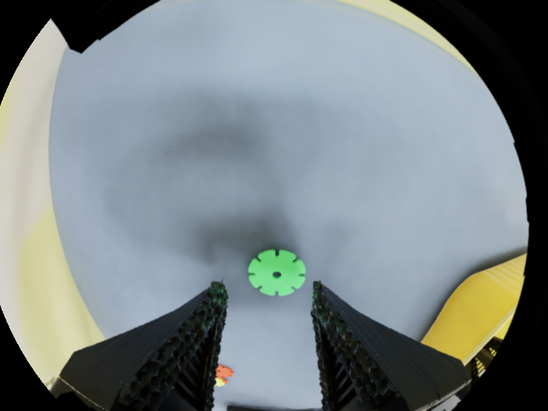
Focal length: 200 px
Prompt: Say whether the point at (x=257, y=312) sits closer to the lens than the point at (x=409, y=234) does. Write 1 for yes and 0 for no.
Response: 0

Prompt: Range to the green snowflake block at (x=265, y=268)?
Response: around 4.3 inches

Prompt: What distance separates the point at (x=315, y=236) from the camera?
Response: around 4.1 inches

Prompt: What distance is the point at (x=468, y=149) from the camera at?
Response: around 3.3 inches

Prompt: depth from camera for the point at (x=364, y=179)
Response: around 3.7 inches

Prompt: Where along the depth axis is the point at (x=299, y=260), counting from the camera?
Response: around 4.3 inches

